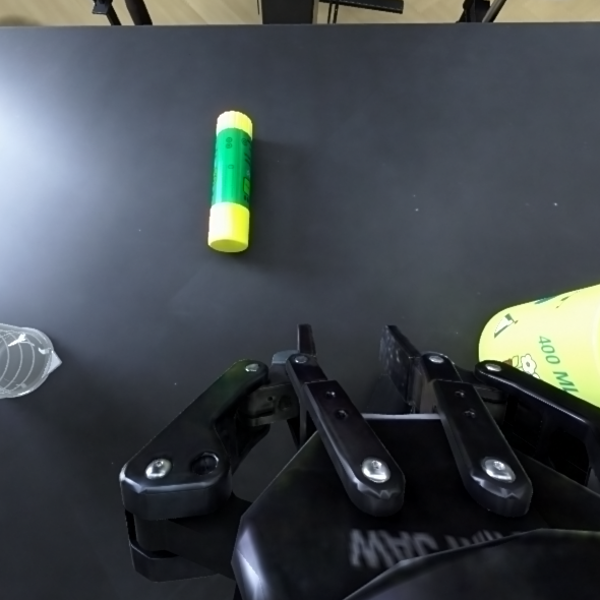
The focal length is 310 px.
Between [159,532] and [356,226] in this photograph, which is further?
[356,226]

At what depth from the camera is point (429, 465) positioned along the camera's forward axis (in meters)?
0.079

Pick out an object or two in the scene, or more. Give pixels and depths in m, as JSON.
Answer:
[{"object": "glue stick", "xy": [232, 142], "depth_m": 0.240}]

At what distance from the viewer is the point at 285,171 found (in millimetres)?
271

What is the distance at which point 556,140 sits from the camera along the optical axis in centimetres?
28.7

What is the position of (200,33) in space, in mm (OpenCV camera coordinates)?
(-105, -277, 295)

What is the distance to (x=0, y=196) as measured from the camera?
0.255 m

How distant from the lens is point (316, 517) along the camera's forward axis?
0.066 m

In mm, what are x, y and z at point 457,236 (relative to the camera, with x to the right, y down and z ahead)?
(129, -56, 266)

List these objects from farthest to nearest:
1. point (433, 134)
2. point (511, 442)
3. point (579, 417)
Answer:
point (433, 134)
point (511, 442)
point (579, 417)

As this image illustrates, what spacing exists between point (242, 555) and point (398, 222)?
0.830 ft

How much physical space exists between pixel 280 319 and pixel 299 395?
0.145 meters

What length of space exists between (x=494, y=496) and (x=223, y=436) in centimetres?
7.0

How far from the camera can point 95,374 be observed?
23.3 cm

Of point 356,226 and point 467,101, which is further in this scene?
point 467,101

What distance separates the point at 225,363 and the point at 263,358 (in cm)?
2.9

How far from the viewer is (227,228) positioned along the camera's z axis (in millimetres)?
226

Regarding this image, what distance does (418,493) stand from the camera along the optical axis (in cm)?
7.2
